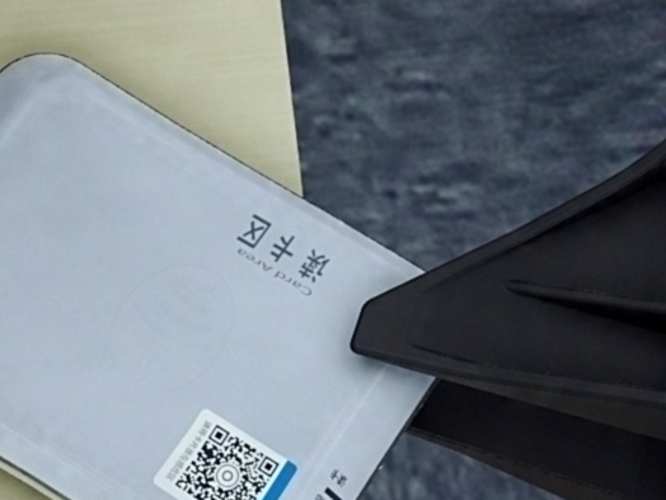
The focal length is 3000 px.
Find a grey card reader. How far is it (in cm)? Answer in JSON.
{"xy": [235, 419], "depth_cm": 66.5}
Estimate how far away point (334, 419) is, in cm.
66.5
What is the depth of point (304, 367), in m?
0.669
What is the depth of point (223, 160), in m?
0.682
